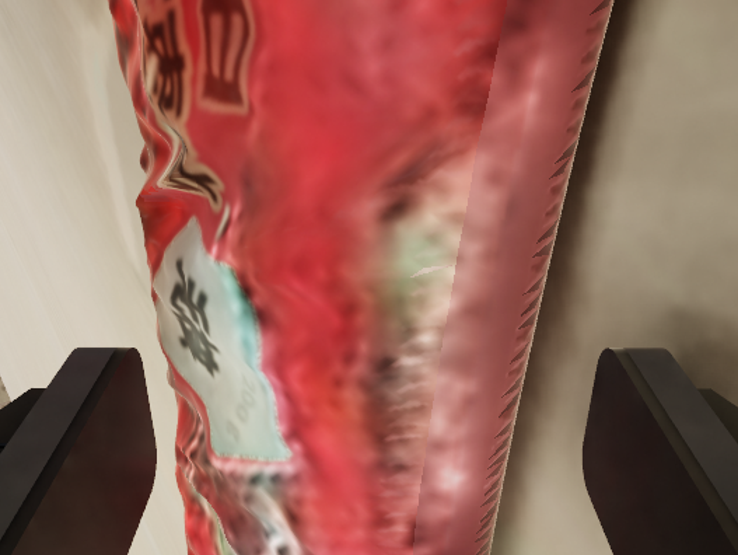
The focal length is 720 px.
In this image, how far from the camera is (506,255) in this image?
0.101 m

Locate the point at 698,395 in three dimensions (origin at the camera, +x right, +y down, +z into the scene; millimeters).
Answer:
(36, 13, 78)

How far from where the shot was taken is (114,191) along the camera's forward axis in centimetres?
28.1

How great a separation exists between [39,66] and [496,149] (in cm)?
28.2

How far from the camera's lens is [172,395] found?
0.292 m

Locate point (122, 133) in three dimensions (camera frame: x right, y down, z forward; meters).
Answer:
(-0.088, -0.051, 0.258)

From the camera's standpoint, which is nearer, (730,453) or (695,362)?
(730,453)

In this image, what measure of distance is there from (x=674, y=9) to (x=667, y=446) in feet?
0.185

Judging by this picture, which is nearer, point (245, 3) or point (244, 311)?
point (245, 3)

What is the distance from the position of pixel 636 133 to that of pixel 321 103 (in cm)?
4.4

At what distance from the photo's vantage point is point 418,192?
97mm

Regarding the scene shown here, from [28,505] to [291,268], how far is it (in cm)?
5.7

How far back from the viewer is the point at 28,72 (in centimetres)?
33.0

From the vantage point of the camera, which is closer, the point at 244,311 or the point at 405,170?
the point at 405,170

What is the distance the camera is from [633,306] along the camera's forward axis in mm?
109

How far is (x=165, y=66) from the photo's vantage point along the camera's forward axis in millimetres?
122

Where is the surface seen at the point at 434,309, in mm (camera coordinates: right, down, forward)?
(9, 5, 104)

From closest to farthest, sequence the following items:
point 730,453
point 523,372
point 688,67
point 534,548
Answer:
point 730,453 < point 688,67 < point 523,372 < point 534,548

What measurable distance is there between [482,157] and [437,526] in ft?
0.211

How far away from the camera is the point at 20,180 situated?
0.399 metres

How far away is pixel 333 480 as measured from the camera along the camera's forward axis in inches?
4.86

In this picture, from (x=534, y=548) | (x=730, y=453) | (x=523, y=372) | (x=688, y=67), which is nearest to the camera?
(x=730, y=453)

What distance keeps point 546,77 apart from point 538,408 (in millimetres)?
64
